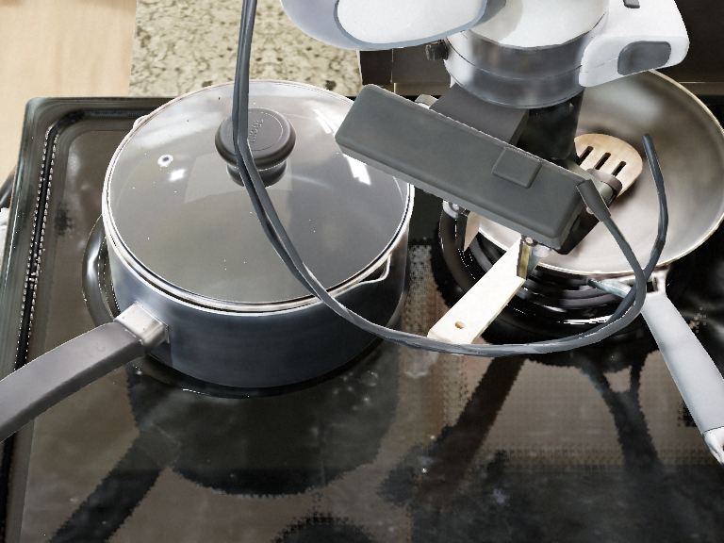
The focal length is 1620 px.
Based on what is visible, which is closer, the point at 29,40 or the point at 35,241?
the point at 35,241

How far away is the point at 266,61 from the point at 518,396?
43.1 centimetres

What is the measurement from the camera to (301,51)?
1397mm

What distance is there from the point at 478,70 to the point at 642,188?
38.1cm

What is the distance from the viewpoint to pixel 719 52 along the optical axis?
1.318 m

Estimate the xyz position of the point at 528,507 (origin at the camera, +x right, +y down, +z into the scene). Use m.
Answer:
(0.107, 0.152, 1.047)

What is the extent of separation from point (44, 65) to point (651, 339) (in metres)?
1.686

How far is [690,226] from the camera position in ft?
3.834

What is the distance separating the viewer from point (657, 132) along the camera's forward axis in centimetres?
122.7

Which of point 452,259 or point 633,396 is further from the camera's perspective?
point 452,259

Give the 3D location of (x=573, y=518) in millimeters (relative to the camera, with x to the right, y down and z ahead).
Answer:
(136, 158, 1042)

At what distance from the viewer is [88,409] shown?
1.088 m

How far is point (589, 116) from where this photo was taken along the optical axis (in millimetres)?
1241

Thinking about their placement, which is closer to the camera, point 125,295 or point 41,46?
point 125,295

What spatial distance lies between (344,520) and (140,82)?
1.612ft

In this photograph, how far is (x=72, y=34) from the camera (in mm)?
2665

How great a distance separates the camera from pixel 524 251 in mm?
1003

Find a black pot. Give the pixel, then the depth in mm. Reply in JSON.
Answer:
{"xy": [149, 311], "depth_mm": 1045}
